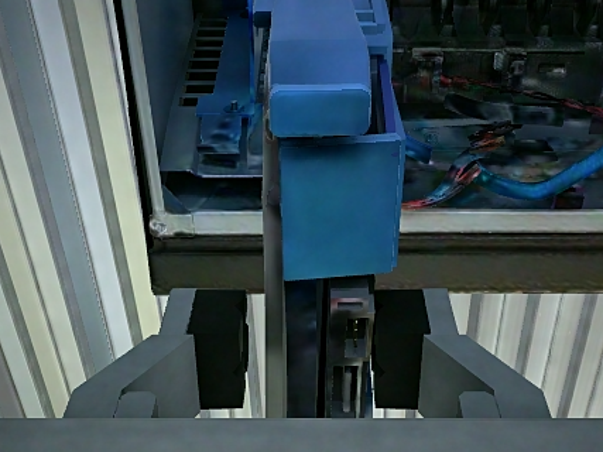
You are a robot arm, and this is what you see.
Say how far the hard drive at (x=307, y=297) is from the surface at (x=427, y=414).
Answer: roughly 32 mm
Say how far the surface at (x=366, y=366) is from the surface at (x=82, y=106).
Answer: roughly 370 mm
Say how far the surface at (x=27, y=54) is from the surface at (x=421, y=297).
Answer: roughly 375 mm
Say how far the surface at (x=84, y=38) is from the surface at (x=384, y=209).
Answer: roughly 366 mm
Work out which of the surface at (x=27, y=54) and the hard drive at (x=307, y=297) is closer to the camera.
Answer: the hard drive at (x=307, y=297)
